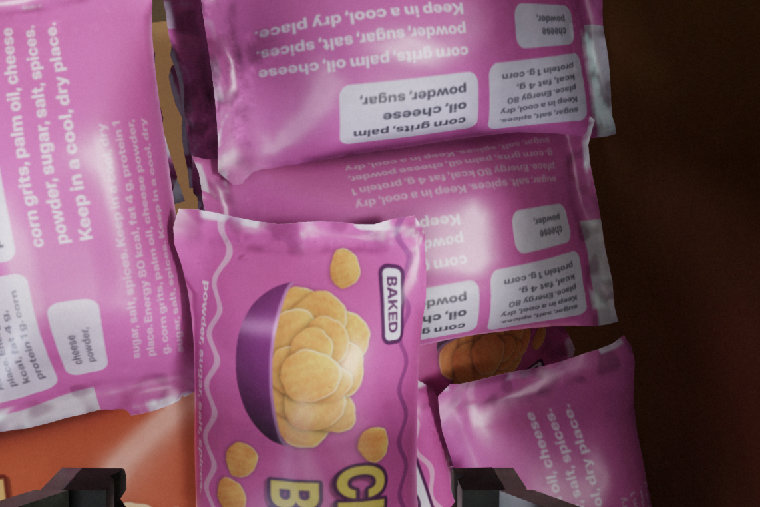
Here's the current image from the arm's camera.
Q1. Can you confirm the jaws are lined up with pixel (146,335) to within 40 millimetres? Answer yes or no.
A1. no

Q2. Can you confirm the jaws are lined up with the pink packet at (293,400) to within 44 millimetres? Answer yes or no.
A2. yes

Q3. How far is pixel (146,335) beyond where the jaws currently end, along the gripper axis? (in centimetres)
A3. Around 4.4 centimetres forward.

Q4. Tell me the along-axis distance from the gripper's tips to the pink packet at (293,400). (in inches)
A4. About 0.8 inches along the axis.

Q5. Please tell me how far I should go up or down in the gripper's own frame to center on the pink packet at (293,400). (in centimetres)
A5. Shift 1.8 centimetres up.

